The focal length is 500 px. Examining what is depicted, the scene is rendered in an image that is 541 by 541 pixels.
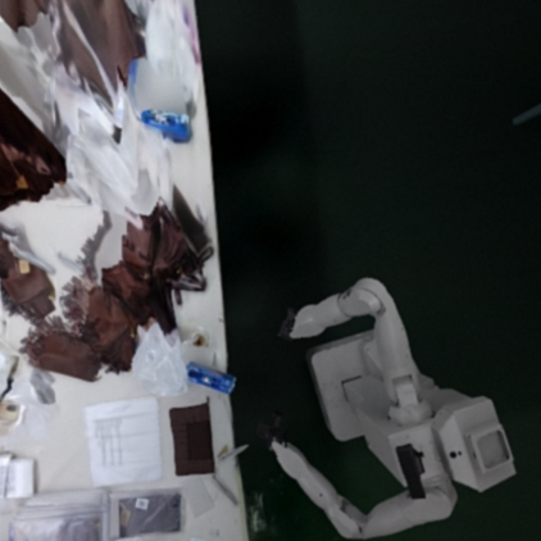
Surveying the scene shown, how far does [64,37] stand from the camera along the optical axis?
218.9 centimetres

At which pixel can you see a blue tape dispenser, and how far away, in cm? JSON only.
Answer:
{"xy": [227, 383], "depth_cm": 223.5}

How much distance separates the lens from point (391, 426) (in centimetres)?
198.3

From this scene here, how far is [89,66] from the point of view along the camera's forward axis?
2.20 metres

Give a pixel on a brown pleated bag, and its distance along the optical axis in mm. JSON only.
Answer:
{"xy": [183, 428], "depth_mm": 2247}

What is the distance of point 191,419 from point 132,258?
76.0 cm

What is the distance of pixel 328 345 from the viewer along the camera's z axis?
9.874 feet

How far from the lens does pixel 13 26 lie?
207.8 cm

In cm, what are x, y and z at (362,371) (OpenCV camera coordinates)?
(50.6, 55.7, 292.8)

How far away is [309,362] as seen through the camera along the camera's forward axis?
2984mm

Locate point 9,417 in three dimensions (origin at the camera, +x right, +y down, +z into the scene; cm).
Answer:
(-116.1, 65.4, 219.6)

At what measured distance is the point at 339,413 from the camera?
114.44 inches

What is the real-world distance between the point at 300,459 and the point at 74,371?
1063 mm

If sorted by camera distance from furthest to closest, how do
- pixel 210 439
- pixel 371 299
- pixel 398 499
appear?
pixel 210 439 > pixel 398 499 > pixel 371 299

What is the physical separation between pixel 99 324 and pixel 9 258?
0.50 meters

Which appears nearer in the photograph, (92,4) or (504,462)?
(504,462)

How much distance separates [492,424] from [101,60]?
2153mm

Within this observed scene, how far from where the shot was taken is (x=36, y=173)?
221.7 cm

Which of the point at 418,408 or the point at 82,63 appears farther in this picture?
the point at 82,63
